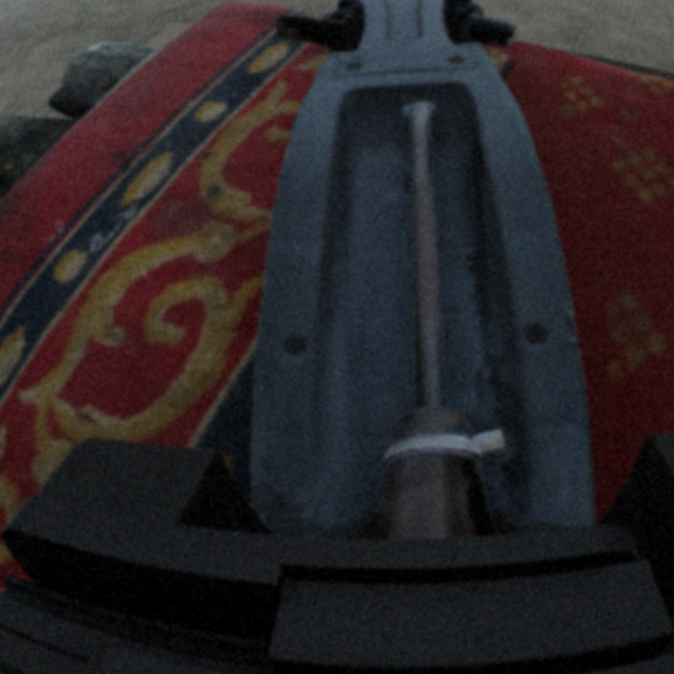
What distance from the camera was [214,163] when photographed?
1.363ft

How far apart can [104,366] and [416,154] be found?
24.8cm

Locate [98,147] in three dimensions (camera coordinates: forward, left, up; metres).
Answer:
(0.451, 0.246, 0.178)

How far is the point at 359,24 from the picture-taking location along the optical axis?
1.279 feet

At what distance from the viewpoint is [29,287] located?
1.232ft

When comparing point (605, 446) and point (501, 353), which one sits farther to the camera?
point (605, 446)

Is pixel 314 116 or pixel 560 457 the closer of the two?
pixel 560 457

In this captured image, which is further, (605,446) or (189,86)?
(189,86)

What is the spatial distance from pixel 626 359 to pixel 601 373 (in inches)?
0.79

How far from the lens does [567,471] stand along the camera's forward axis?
0.16 meters

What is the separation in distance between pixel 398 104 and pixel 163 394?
233 mm

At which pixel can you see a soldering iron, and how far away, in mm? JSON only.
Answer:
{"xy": [434, 468], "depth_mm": 144}

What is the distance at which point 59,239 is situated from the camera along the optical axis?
39.7cm

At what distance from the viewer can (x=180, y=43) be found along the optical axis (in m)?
0.53

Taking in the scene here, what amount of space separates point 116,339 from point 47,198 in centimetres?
19.7

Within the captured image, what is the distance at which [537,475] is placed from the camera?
0.543 feet

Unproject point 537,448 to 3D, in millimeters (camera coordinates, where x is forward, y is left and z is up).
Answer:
(170, -70, -42)

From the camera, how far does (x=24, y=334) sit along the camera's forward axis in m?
0.35
